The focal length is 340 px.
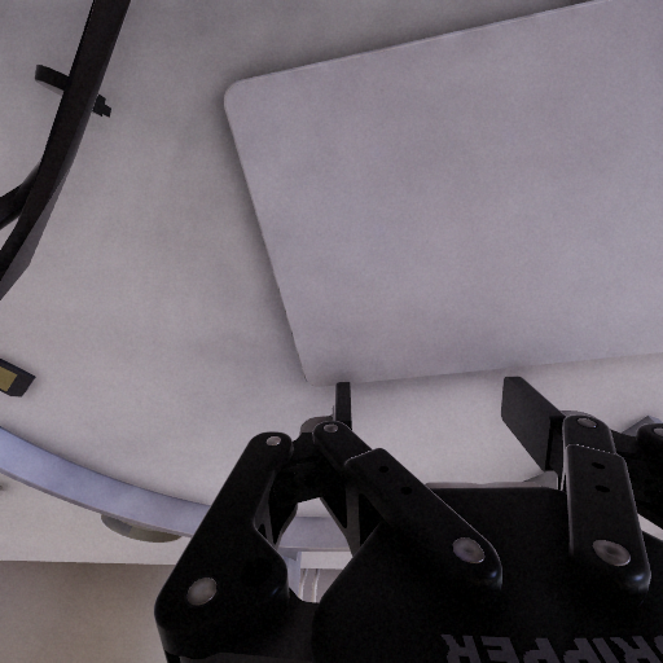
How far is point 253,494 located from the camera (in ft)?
0.286

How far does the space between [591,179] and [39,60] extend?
0.171 meters

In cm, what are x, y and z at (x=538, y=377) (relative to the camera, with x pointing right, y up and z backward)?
(10.2, -2.3, -17.0)

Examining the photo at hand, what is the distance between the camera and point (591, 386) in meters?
0.172

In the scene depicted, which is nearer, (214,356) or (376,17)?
(376,17)

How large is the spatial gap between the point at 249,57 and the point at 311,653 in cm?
14.3

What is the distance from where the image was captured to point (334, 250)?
12.5 cm

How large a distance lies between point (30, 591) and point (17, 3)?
1.597ft

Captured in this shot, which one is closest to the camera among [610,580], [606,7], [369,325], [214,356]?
[610,580]

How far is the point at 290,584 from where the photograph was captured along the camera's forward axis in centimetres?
25.1

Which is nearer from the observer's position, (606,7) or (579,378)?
(606,7)

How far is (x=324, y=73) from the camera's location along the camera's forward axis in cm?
9.6

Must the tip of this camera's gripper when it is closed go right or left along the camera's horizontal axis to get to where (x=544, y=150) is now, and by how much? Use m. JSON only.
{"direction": "right", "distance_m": 0.021}

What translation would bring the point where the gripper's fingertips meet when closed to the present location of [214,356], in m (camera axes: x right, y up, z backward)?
(-0.102, 0.016, -0.004)

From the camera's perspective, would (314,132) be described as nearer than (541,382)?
Yes

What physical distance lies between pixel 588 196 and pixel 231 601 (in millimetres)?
146

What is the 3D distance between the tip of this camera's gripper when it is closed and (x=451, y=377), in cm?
1.9

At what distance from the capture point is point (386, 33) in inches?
3.74

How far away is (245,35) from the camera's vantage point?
3.79 inches

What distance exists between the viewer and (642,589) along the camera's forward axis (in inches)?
2.27

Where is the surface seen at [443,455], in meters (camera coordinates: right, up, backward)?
(0.069, -0.076, -0.211)

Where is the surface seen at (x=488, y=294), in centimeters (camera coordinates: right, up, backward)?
(6.1, 1.4, -13.2)

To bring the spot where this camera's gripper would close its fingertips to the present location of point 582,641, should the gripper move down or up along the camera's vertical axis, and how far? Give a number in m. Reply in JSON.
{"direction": "down", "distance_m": 0.021}

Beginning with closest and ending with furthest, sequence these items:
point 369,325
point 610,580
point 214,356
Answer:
1. point 610,580
2. point 369,325
3. point 214,356

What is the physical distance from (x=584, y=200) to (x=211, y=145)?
0.405ft

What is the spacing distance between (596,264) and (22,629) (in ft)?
1.742

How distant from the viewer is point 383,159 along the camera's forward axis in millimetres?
108
